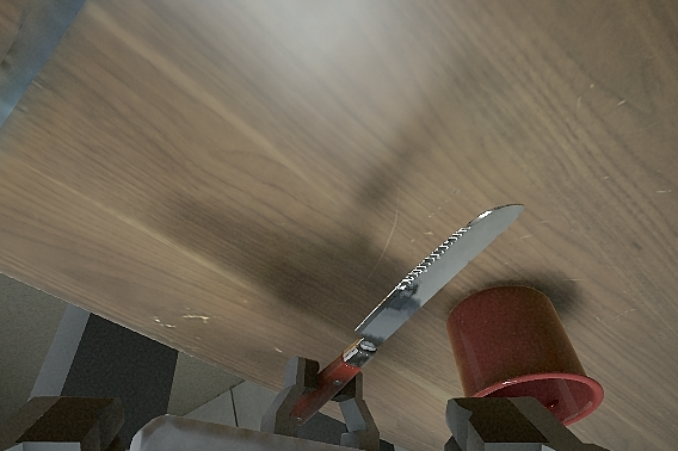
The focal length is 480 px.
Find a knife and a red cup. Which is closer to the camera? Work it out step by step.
Knife: at (438, 270), depth ≈ 21.3 cm
Red cup: at (532, 360), depth ≈ 31.2 cm
Depths: 21.3 < 31.2
Closer to the camera: knife
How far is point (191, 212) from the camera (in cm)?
31.0
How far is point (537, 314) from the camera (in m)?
0.338
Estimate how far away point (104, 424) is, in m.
0.080
